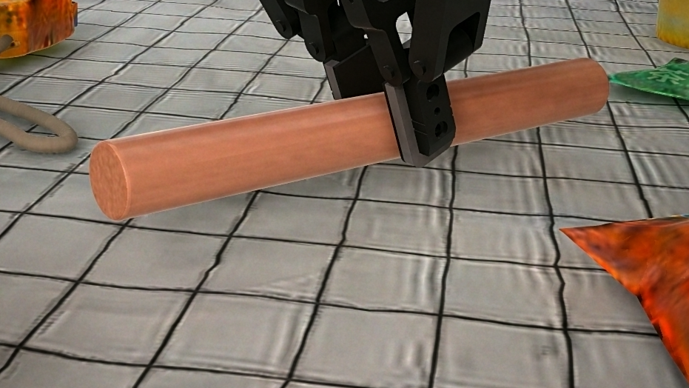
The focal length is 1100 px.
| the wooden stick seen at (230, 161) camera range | 36.4cm |
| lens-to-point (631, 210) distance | 43.2cm |
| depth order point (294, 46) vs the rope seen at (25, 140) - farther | Point (294, 46) |
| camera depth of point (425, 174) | 46.4cm |
